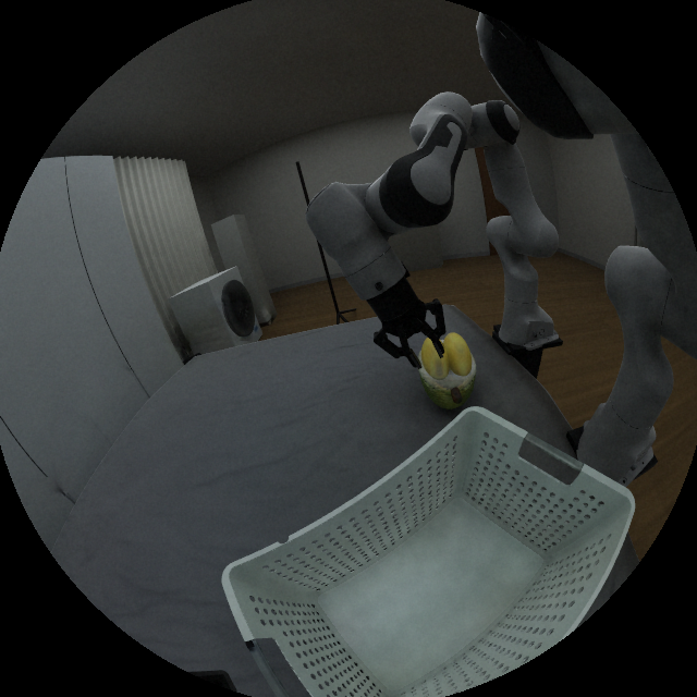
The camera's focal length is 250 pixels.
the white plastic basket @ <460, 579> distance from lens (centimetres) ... 23
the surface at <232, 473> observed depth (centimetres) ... 51
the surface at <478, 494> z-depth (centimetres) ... 31
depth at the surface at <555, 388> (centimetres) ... 108
